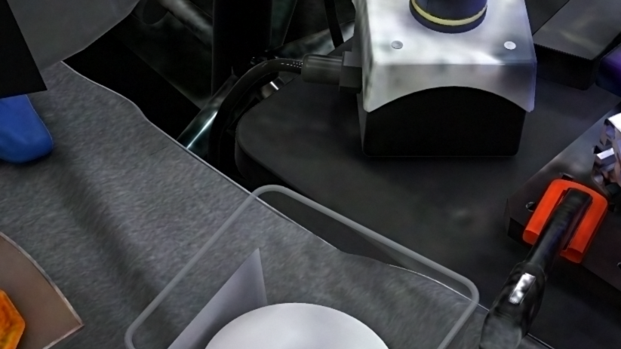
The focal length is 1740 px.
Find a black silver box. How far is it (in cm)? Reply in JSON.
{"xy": [407, 106], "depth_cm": 80.0}
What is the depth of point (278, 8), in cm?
183.1
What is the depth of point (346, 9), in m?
1.990
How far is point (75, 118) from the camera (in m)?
0.820
